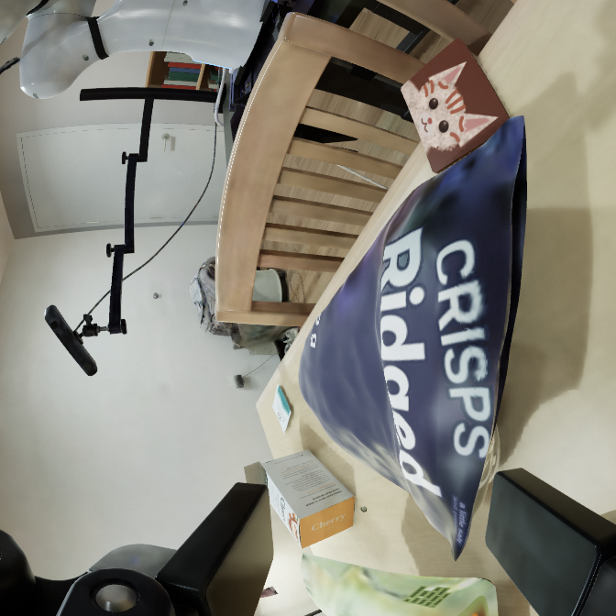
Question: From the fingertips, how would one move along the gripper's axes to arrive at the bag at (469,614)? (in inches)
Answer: I'd say 3.7 inches right, 7.4 inches down and 4.7 inches forward.

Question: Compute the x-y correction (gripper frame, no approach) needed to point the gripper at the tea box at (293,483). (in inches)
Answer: The in-plane displacement from the gripper axis to the tea box at (293,483) amounts to 3.1 inches left and 6.2 inches down.

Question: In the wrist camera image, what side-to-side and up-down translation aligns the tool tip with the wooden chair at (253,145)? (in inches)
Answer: 4.5 inches left and 10.7 inches up should do it.

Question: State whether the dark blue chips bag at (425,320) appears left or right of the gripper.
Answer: Pretty sure it's right.

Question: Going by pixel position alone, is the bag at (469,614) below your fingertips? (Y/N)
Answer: Y.

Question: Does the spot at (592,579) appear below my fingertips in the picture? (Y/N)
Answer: Y.

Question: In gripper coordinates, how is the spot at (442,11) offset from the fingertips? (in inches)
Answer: It's 3.4 inches right, 13.5 inches up and 3.6 inches forward.

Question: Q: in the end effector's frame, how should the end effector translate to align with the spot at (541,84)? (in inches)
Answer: 4.8 inches right and 8.0 inches up to line up with the spot at (541,84).

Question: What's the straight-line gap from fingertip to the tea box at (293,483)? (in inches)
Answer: 15.9 inches.

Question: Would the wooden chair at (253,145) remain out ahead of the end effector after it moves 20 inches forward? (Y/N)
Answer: N

